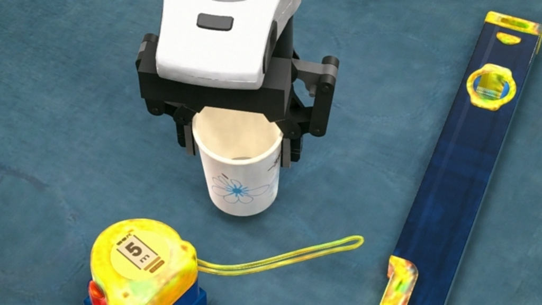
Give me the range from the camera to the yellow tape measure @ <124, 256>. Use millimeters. 887 mm.
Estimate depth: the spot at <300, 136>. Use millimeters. 936 mm.
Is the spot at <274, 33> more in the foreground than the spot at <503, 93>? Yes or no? Yes.
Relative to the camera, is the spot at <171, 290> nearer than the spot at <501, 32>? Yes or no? Yes.
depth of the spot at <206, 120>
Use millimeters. 968 mm.
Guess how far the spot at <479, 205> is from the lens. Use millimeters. 990 mm.
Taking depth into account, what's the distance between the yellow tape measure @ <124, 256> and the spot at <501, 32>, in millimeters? 398 mm.
